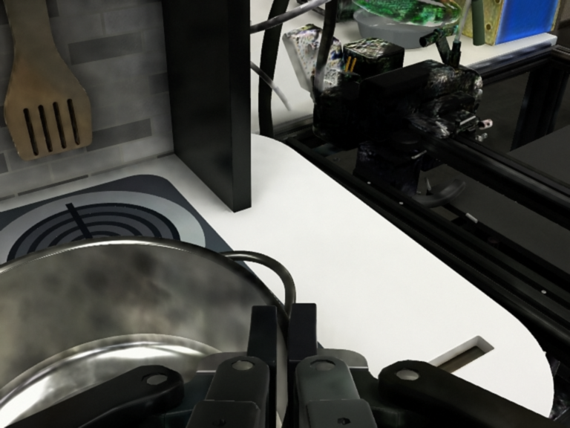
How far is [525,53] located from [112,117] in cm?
52.3

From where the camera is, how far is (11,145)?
1.205ft

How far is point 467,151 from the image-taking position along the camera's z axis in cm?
46.1

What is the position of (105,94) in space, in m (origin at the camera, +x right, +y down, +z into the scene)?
(-0.109, -0.072, 0.384)

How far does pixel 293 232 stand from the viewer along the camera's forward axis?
1.178 feet

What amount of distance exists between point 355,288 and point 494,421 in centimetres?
20.4

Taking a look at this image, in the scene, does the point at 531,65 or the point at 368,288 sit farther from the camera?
the point at 531,65

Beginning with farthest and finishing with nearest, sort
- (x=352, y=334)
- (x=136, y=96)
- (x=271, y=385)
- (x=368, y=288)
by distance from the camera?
(x=136, y=96) > (x=368, y=288) > (x=352, y=334) > (x=271, y=385)

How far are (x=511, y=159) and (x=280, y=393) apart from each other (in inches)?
12.35

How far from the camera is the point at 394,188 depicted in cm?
48.6

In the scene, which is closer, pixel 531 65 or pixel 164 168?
pixel 164 168

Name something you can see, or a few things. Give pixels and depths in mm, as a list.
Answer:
- wooden spatula [45, 73]: 345 mm

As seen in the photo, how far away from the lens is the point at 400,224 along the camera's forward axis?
435 millimetres

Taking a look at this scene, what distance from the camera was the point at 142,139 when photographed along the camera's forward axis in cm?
41.3

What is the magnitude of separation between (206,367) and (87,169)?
28.1 centimetres

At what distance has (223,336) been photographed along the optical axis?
0.748 feet

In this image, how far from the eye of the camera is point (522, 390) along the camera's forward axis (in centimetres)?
26.8

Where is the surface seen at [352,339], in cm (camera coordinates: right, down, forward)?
(3.1, 5.8, 29.1)
